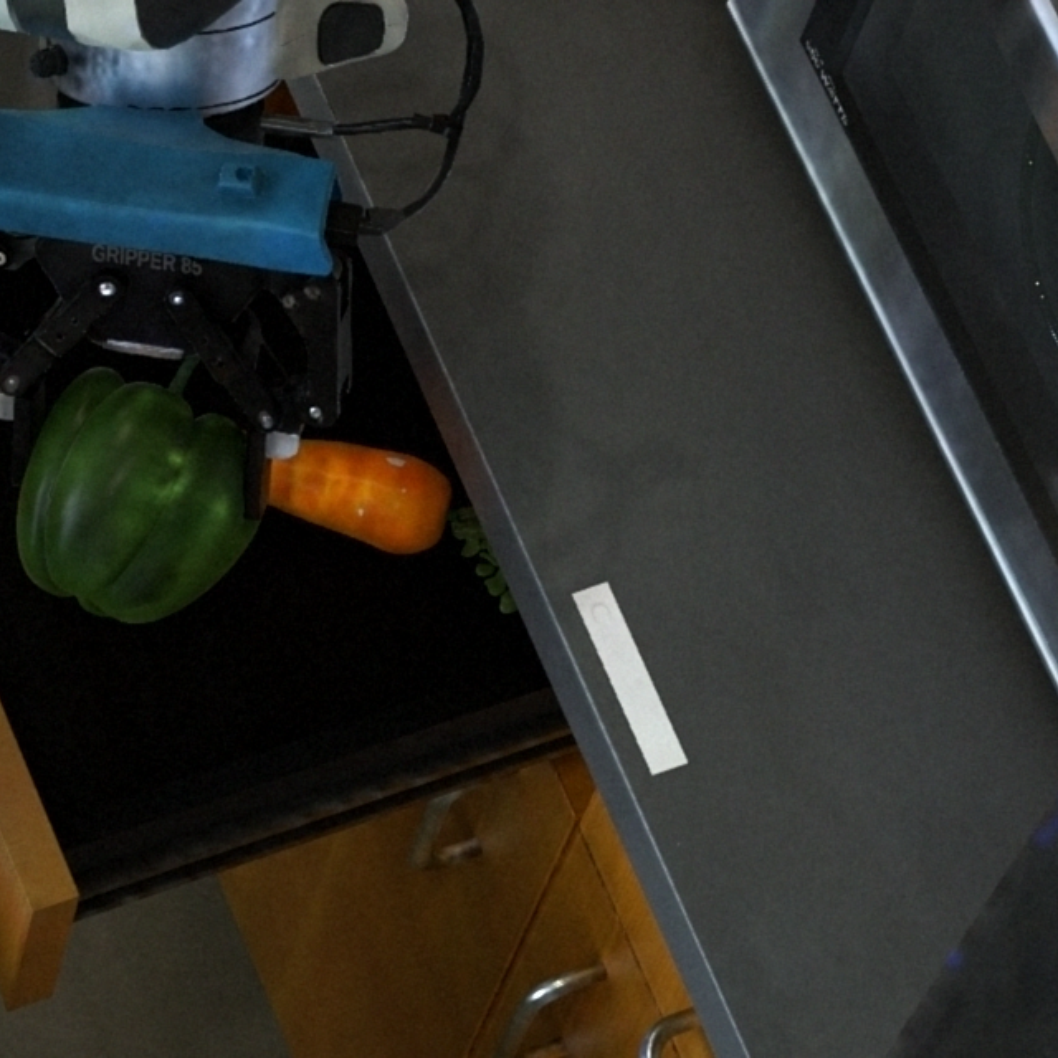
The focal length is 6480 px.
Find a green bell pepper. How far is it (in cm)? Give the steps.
Pixel: (119, 531)
Endpoints: (118, 373), (150, 621)
Span in the image = sqrt((150 - 118)**2 + (621 - 373)**2) = 250 px
True span ~ 9.1 cm
Distance from the camera = focal length * true span / span in the image = 6480 * 9.1 / 250 = 235.9 cm
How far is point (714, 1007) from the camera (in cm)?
233.6
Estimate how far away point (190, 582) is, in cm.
235.6
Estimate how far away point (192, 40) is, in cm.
224.0
